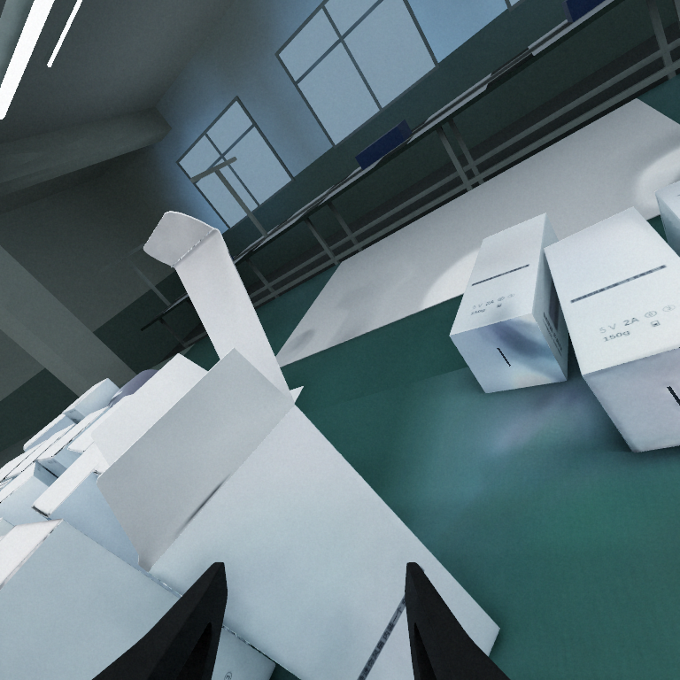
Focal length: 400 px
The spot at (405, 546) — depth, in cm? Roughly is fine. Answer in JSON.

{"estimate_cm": 18}

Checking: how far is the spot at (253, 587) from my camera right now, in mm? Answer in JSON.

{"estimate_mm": 137}

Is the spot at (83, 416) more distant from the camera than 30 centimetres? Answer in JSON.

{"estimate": true}

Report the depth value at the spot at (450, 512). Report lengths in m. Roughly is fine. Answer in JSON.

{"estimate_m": 0.29}

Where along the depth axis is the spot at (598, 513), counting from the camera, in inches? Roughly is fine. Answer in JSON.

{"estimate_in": 9}

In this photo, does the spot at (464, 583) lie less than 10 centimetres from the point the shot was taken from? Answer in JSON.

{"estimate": false}

